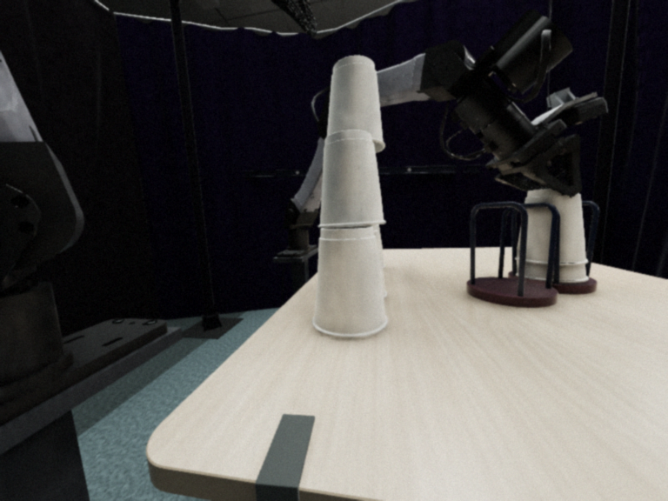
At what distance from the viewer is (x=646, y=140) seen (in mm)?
1231

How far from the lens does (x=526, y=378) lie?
0.182m

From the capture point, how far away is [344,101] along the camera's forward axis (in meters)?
0.324

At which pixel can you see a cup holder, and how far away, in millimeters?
(488, 286), 359 millimeters

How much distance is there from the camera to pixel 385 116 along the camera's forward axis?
179.4 cm

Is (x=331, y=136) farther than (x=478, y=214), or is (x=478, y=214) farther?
(x=478, y=214)

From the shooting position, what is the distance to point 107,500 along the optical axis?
0.695 meters

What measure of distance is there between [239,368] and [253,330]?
164.4cm

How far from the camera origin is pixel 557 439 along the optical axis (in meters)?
0.134

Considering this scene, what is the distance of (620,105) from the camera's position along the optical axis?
1.354m

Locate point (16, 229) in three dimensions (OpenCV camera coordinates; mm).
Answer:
(-169, -11, 131)

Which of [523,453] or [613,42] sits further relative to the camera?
[613,42]

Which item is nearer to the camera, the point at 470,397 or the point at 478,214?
the point at 470,397

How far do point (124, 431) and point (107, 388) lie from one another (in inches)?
15.43

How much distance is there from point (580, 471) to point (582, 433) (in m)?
0.029

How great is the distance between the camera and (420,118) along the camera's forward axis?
169.4 cm

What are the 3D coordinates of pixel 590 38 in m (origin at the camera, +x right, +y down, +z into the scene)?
(1.498, -1.238, 1.446)

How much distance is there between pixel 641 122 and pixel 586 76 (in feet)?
1.520
